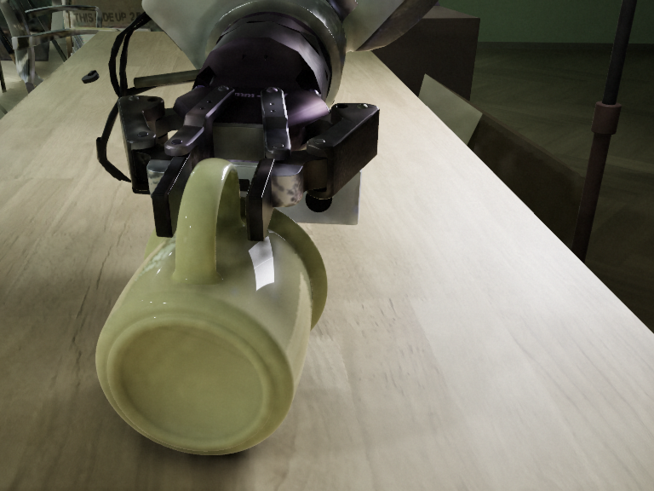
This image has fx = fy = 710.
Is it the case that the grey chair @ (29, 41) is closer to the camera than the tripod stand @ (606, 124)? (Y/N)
N
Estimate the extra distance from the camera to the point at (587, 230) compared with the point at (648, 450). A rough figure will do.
0.72 m
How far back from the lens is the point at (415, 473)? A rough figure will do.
0.31 m
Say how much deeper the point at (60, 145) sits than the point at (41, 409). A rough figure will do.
0.38 m
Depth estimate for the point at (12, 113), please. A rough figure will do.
0.82 m
